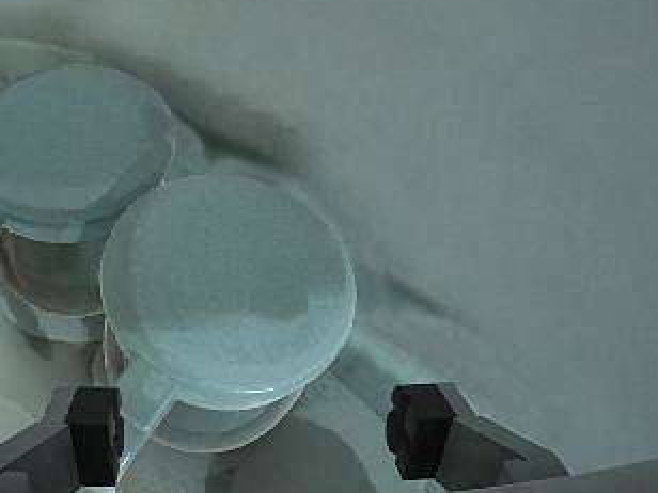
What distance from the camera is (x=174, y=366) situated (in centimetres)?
14.5

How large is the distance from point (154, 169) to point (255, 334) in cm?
7.3

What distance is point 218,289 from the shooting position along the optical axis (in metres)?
0.163

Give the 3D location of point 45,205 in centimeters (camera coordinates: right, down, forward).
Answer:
(-9.3, -1.5, 16.1)

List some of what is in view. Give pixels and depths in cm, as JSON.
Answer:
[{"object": "clear teal-lidded jar", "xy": [201, 319], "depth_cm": 15.6}]

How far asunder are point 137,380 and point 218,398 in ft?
0.080

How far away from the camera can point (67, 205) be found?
0.538ft

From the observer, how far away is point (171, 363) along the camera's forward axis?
14.5cm

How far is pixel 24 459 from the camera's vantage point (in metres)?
0.081

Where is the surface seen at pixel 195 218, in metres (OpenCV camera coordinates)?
(-0.045, -0.010, 0.177)

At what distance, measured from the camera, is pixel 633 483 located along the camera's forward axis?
0.079m

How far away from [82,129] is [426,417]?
158 mm

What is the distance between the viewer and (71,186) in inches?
6.63

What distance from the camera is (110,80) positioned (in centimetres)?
20.6
